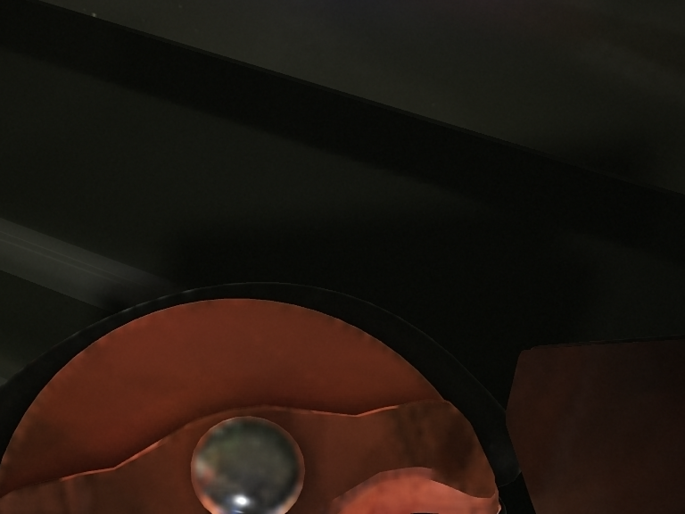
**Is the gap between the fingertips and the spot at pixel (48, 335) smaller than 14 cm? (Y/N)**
N

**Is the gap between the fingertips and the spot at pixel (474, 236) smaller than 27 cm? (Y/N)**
Y

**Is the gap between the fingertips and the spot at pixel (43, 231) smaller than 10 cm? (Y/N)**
N

